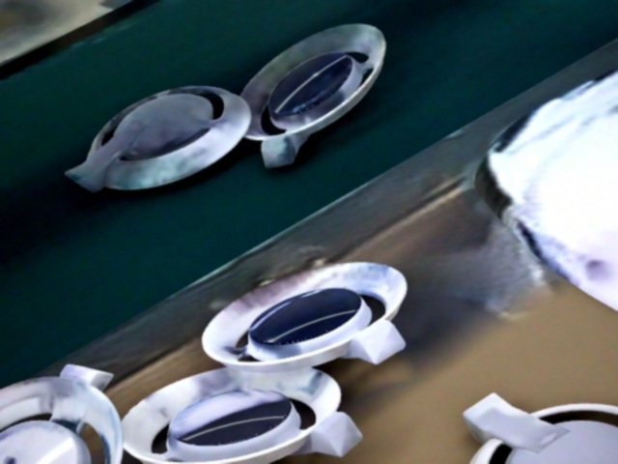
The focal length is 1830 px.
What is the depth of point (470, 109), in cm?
140.6
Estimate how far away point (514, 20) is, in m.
1.503
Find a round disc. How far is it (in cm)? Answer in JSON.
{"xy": [323, 322], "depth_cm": 115.0}
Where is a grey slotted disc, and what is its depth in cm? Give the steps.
Position in the image: (150, 130)
Edge pixels: (70, 178), (246, 103)
Span in pixels = sqrt((246 - 70)**2 + (178 - 103)**2) = 191 px
Physical span ~ 14.9 cm
Distance from the camera = focal length * physical span / span in pixels = 1830 * 14.9 / 191 = 142.8 cm
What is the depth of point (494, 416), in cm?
107.8
